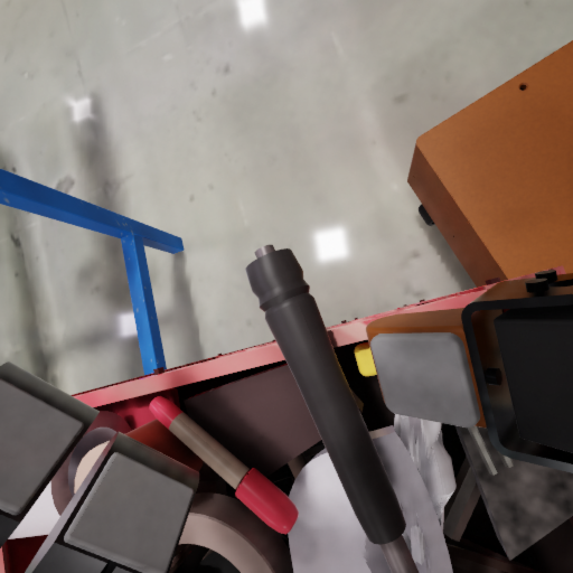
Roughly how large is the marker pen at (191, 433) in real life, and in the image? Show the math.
True size ≈ 6.5 cm
Edge pixels: (152, 399), (242, 479)
Apparent size = √((242 − 152)² + (479 − 399)²) = 120 px
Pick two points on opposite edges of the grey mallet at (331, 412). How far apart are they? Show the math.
True size ≈ 2.0 cm
Edge pixels: (313, 421), (355, 402)
Apparent size = √((355 − 313)² + (421 − 402)²) = 46 px
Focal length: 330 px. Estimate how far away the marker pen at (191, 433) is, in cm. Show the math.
Depth = focal length × true size ÷ apparent size = 330 × 6.5 ÷ 120 = 17.9 cm
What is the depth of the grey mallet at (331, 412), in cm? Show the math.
Depth = focal length × true size ÷ apparent size = 330 × 2.0 ÷ 46 = 14.3 cm
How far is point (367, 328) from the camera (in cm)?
9.8
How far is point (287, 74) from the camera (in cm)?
94.2
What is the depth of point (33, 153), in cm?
117.8
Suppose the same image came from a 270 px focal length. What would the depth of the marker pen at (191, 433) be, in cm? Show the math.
Depth = focal length × true size ÷ apparent size = 270 × 6.5 ÷ 120 = 14.6 cm
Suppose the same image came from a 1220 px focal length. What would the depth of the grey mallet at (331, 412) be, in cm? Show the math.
Depth = focal length × true size ÷ apparent size = 1220 × 2.0 ÷ 46 = 53.0 cm
